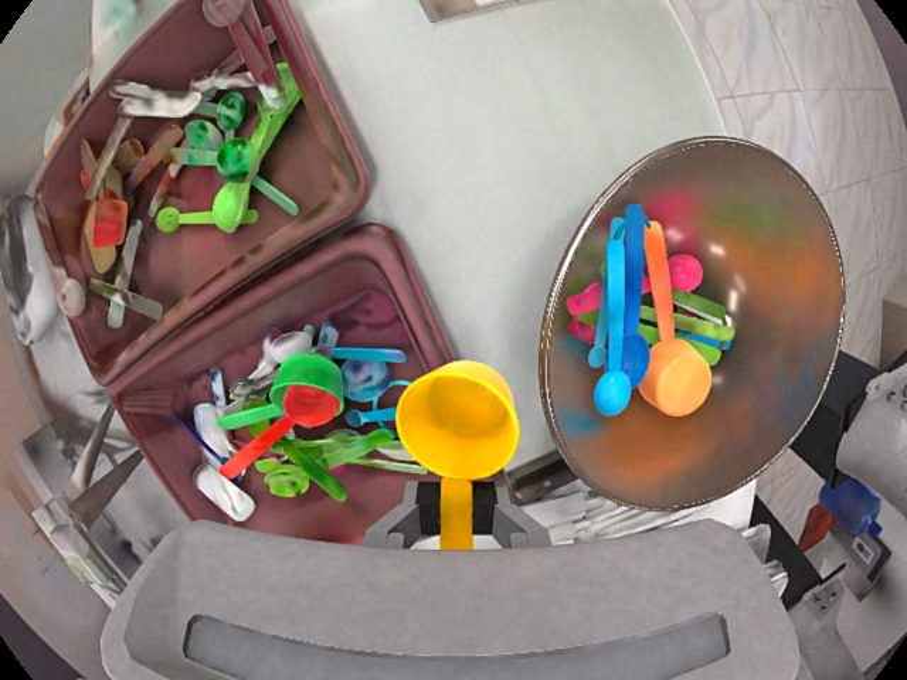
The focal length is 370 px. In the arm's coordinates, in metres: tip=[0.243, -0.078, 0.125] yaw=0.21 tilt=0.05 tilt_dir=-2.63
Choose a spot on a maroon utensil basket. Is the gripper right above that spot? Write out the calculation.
Maroon utensil basket: pixel (265, 82)
Going straight down, the gripper lands at: (462, 406)
Error right in the picture: about -0.131 m
Error up in the picture: about 0.215 m
Picture right, in the arm's axes = (cos(yaw), sin(yaw)) = (cos(0.21), sin(0.21)) = (0.978, 0.208)
Picture up, in the arm's axes = (-sin(yaw), cos(yaw)) = (-0.208, 0.978)
Move = error right * picture right + error up * picture up = -0.131 * (0.978, 0.208) + 0.215 * (-0.208, 0.978) = (-0.173, 0.183) m
New position = tip + move = (0.243, -0.078) + (-0.173, 0.183) = (0.070, 0.105) m
Distance to move = sqrt((-0.173)^2 + 0.183^2) = 0.252 m
Lined up (within 0.02 m)? 0.252 >= 0.02, so no
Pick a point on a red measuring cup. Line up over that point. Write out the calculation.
Red measuring cup: pixel (311, 405)
Going straight down, the gripper lands at: (462, 406)
Error right in the picture: about -0.124 m
Error up in the picture: about -0.030 m
Picture right, in the arm's axes = (cos(yaw), sin(yaw)) = (cos(0.21), sin(0.21)) = (0.978, 0.208)
Picture up, in the arm's axes = (-sin(yaw), cos(yaw)) = (-0.208, 0.978)
Move = error right * picture right + error up * picture up = -0.124 * (0.978, 0.208) + (-0.030) * (-0.208, 0.978) = (-0.115, -0.055) m
New position = tip + move = (0.243, -0.078) + (-0.115, -0.055) = (0.128, -0.133) m
Distance to move = sqrt((-0.115)^2 + (-0.055)^2) = 0.127 m
Already lined up (within 0.02 m)? 0.127 >= 0.02, so no
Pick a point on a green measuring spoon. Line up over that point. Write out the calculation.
Green measuring spoon: pixel (245, 159)
Going straight down, the gripper lands at: (462, 406)
Error right in the picture: about -0.160 m
Error up in the picture: about 0.167 m
Picture right, in the arm's axes = (cos(yaw), sin(yaw)) = (cos(0.21), sin(0.21)) = (0.978, 0.208)
Picture up, in the arm's axes = (-sin(yaw), cos(yaw)) = (-0.208, 0.978)
Move = error right * picture right + error up * picture up = -0.160 * (0.978, 0.208) + 0.167 * (-0.208, 0.978) = (-0.191, 0.130) m
New position = tip + move = (0.243, -0.078) + (-0.191, 0.130) = (0.052, 0.052) m
Distance to move = sqrt((-0.191)^2 + 0.130^2) = 0.231 m
Already lined up (within 0.02 m)? 0.231 >= 0.02, so no
